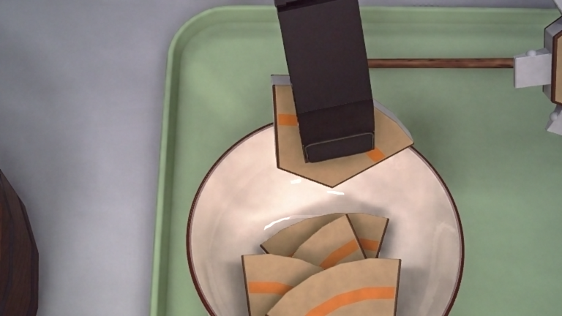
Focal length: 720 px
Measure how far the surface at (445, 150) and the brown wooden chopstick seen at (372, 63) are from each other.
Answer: 6.4 cm
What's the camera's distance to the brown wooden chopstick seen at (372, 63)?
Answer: 40.6 cm
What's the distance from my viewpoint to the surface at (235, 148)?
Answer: 31.2 cm
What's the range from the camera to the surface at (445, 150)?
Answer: 38.9 cm
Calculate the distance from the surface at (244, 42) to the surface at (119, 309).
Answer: 16.5 cm
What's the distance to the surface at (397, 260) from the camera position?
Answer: 30.4 cm
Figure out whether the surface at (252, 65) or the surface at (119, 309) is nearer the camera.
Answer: The surface at (119, 309)
